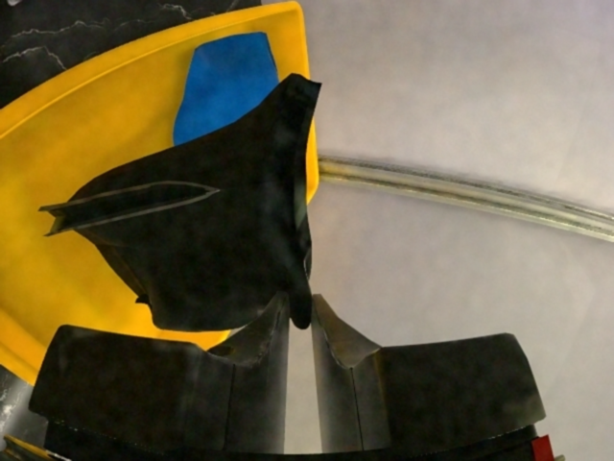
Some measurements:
viewer distance to point x=260, y=66: 27.8 centimeters
estimated depth of point x=595, y=92: 22.9 centimeters
farther one between point x=27, y=385 and point x=527, y=316: Point x=527, y=316
distance from camera to point x=40, y=357: 12.1 centimeters
true distance point x=71, y=291 to point x=273, y=282: 15.7 centimeters
point x=71, y=291 depth from viewpoint: 17.2 centimeters
